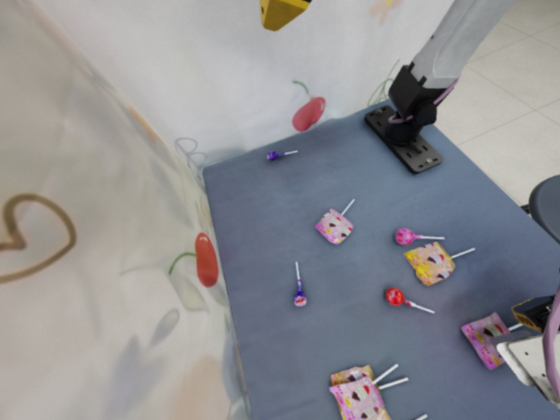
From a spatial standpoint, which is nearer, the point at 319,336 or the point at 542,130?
the point at 319,336

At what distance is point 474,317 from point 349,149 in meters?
0.387

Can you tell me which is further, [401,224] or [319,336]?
[401,224]

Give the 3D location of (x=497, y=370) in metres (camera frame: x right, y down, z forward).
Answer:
(0.318, 0.234, 0.278)

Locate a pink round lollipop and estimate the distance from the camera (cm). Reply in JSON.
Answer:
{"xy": [410, 237], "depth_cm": 34.1}

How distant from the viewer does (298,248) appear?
394 millimetres

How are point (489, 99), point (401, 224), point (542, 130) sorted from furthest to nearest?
point (489, 99) > point (542, 130) > point (401, 224)

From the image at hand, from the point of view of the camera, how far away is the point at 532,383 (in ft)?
0.681

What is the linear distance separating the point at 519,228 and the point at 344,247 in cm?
31.3

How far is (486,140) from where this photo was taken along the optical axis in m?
1.216

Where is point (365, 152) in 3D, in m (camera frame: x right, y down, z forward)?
(0.207, -0.138, 0.459)

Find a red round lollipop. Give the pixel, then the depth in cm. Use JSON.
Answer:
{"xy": [391, 293], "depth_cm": 31.5}

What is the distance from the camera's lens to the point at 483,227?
0.354 metres

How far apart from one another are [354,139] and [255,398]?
556mm

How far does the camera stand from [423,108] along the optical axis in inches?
12.64

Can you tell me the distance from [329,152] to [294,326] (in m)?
0.387

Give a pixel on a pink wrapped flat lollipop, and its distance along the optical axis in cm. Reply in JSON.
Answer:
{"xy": [356, 405], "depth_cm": 27.4}

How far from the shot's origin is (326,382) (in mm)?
304

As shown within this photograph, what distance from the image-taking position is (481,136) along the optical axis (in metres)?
1.231

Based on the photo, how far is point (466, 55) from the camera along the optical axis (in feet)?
0.888

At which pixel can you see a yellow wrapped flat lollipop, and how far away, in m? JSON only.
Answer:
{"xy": [365, 372], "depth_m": 0.296}
